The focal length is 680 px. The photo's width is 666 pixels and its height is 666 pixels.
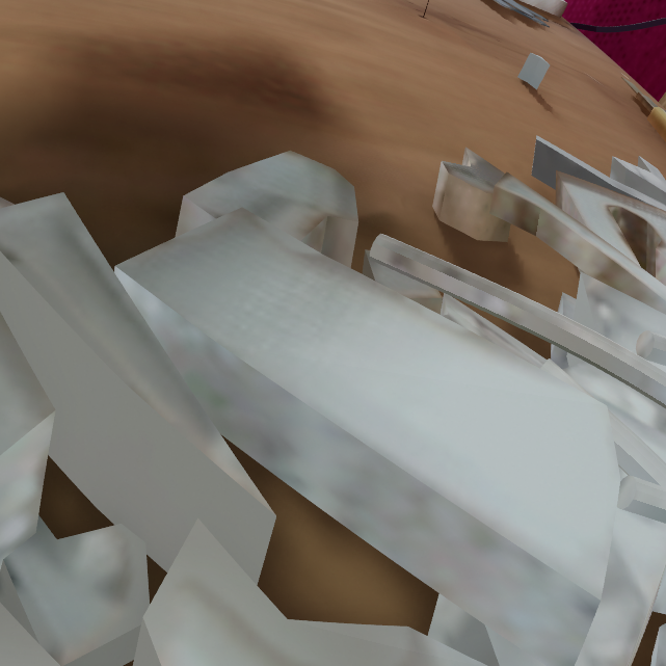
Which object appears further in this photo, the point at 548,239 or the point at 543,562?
the point at 548,239

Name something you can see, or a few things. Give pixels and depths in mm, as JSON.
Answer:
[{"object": "long foam offcut", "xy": [477, 451], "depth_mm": 64}]

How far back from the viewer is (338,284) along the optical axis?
79mm

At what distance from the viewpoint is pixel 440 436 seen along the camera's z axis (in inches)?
2.55

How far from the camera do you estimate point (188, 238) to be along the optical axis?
0.083 meters

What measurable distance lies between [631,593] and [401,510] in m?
0.031

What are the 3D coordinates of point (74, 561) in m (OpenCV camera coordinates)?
(-0.025, 0.023, 0.061)

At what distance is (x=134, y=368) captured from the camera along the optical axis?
0.213 feet

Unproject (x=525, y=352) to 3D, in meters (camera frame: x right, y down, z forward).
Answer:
(0.028, 0.003, 0.098)

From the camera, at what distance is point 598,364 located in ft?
0.289

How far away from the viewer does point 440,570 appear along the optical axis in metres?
0.063

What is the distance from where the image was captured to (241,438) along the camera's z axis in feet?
0.235

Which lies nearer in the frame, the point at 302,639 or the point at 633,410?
the point at 302,639

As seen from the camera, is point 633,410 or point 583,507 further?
point 633,410

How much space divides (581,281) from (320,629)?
3.04 inches

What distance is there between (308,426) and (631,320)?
0.225 feet

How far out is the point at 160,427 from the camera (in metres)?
0.063

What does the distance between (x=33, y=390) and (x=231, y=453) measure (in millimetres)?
20
